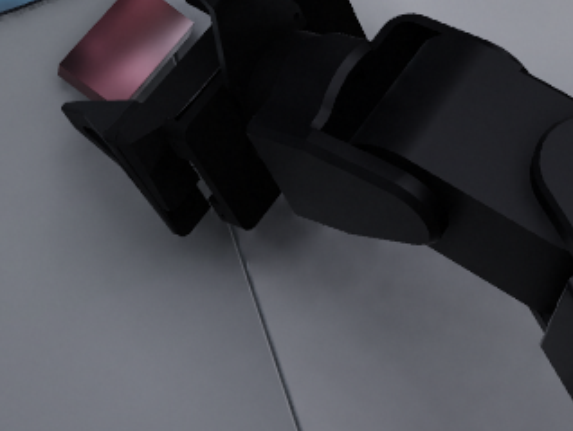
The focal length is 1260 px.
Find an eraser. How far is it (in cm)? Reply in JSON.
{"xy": [159, 27], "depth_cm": 59.8}
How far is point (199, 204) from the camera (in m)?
0.542
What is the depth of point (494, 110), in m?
0.456
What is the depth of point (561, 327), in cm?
44.3
